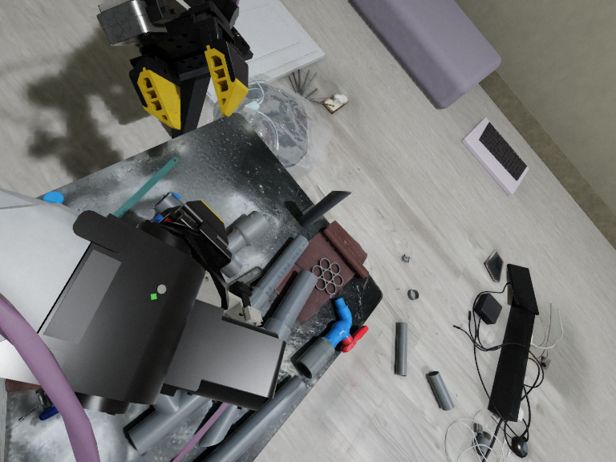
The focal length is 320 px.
Input: How much larger is the depth of the spot at (32,109) than that of the blue tap located at (327,344)?
Output: 19 cm.
Input: Give me the direct distance from the spot at (32,109) to the gray pipe located at (244,431).
Output: 82 cm.
Input: Tell me the distance from the camera to the spot at (43,305).
Output: 11 cm.
Input: Is it the spot at (252,160) or the gray pipe located at (244,431) that's farther from the camera?
Output: The spot at (252,160).
Input: How far back from the lens is the spot at (384,103)?
Output: 133 cm.
Input: Please report the distance between the lens and the spot at (414,339).
Output: 98 cm.
Input: How far off is the spot at (410,358) from whoever took this picture?
Output: 95 cm.
Input: Are the camera and the spot at (349,14) less than 300 cm apart? Reply YES or NO.
Output: YES.
